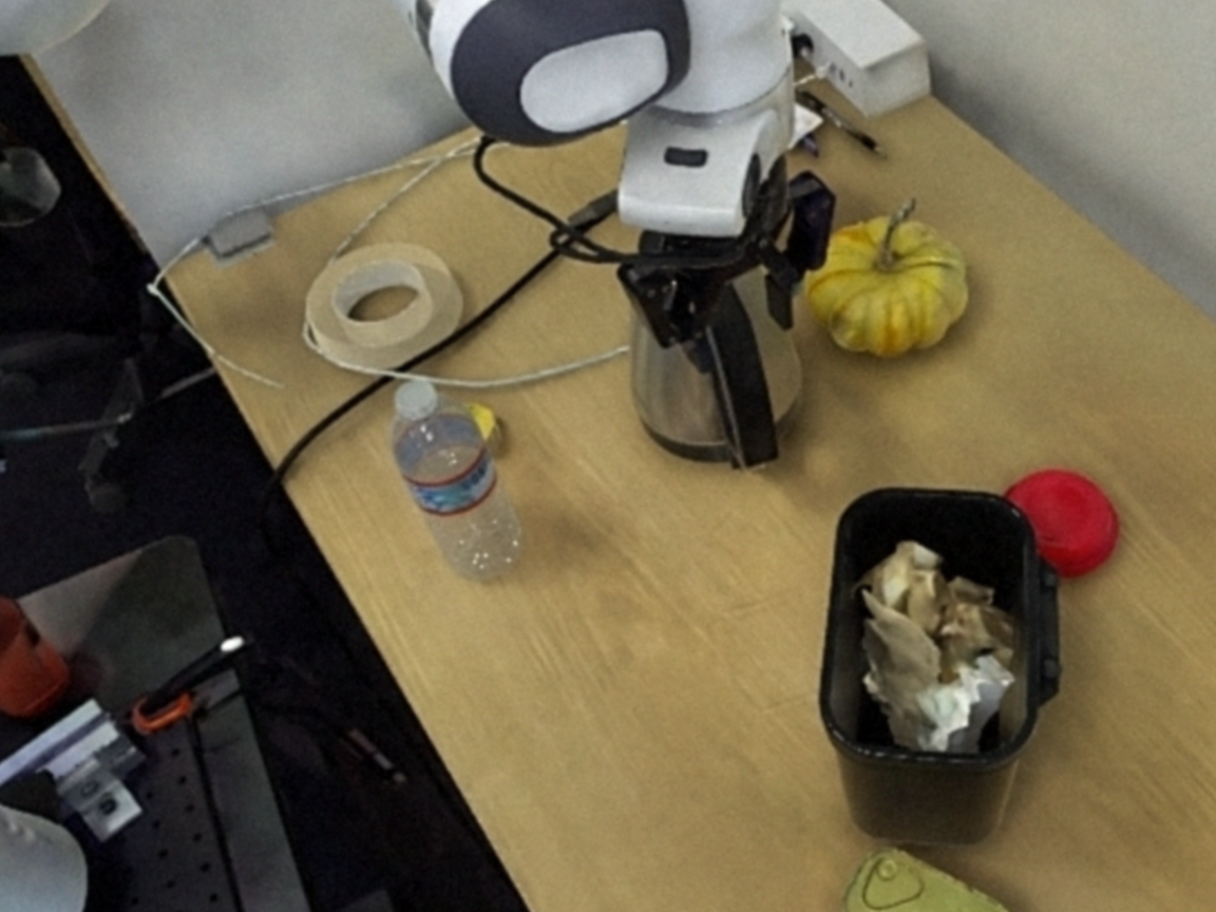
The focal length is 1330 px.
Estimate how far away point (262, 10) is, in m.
1.193
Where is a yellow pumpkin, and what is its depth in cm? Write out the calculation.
Pixel: (901, 289)
Edges: (831, 332), (942, 240)
Size in the image = √((942 - 831)² + (332 - 240)²) = 144 px
True size ≈ 12.9 cm
Depth = focal length × true size / size in the image = 1330 × 12.9 / 144 = 119.1 cm
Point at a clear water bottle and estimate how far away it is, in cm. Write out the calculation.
Pixel: (454, 450)
Edges: (418, 508), (495, 469)
Size in the image = √((495 - 418)² + (508 - 469)²) = 86 px
True size ≈ 6.2 cm
Depth = focal length × true size / size in the image = 1330 × 6.2 / 86 = 95.9 cm
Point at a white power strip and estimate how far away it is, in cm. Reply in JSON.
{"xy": [870, 79], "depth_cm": 130.8}
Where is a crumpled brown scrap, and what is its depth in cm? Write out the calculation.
Pixel: (897, 667)
Edges: (884, 712), (914, 543)
Size in the image = √((914 - 884)² + (712 - 543)²) = 172 px
True size ≈ 11.1 cm
Depth = focal length × true size / size in the image = 1330 × 11.1 / 172 = 85.8 cm
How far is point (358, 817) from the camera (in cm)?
181.7
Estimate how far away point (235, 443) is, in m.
2.215
